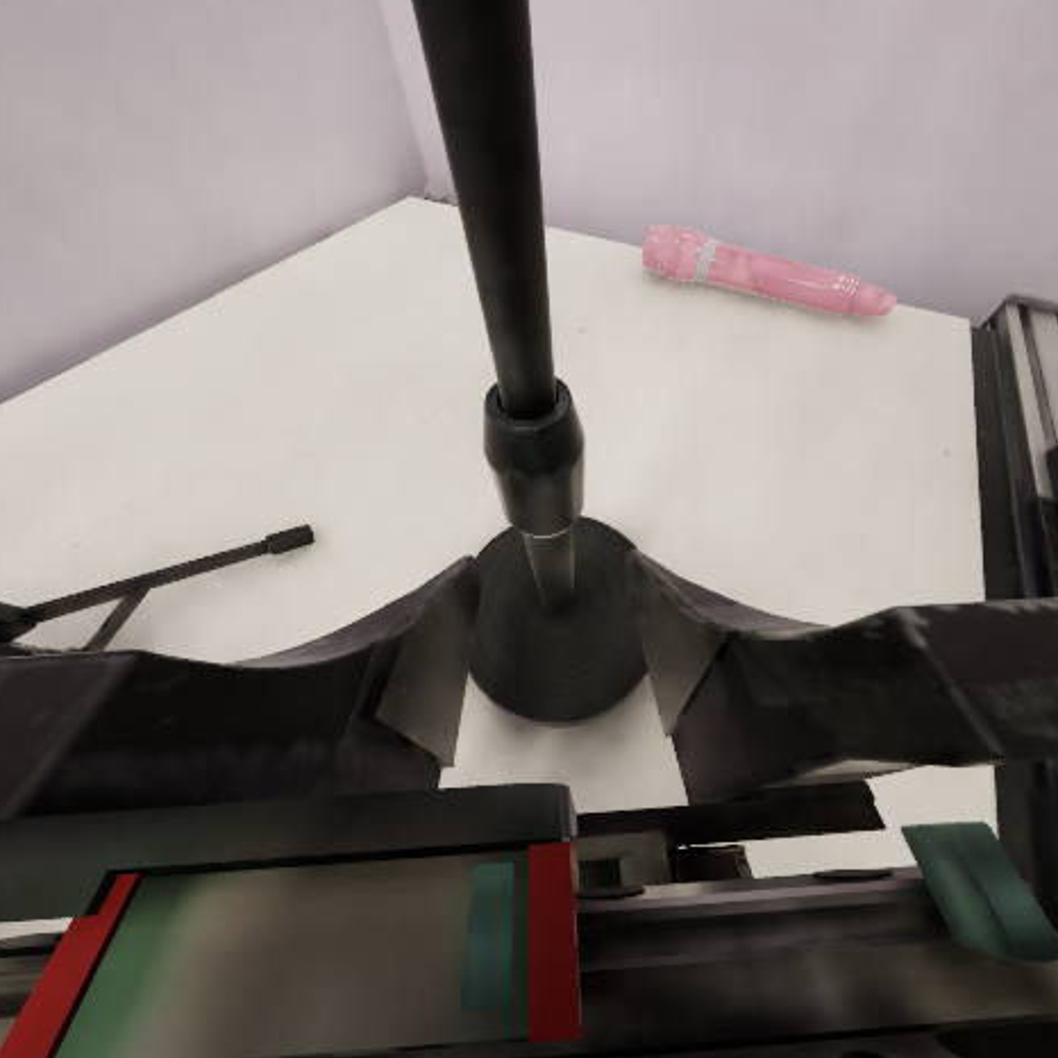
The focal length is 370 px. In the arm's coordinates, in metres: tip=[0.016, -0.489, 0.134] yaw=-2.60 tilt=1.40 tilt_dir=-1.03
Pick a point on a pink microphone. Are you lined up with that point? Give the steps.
Pink microphone: at (770, 271)
Going straight down, the gripper lands at: (557, 595)
Offset right in the image ≈ 0.213 m
Offset up in the image ≈ 0.292 m
Image right, in the arm's axes = (cos(yaw), sin(yaw)) = (cos(-2.60), sin(-2.60)) = (-0.857, -0.516)
Image up, in the arm's axes = (-sin(yaw), cos(yaw)) = (0.516, -0.857)
Move = offset right * image right + offset up * image up = 0.213 * (-0.857, -0.516) + 0.292 * (0.516, -0.857) = (-0.032, -0.360) m
Target = tip + move = (0.016, -0.489) + (-0.032, -0.360) = (-0.016, -0.849) m
Distance to move = sqrt((-0.032)^2 + (-0.360)^2) = 0.361 m
Lined up (within 0.02 m)? 0.361 >= 0.02, so no
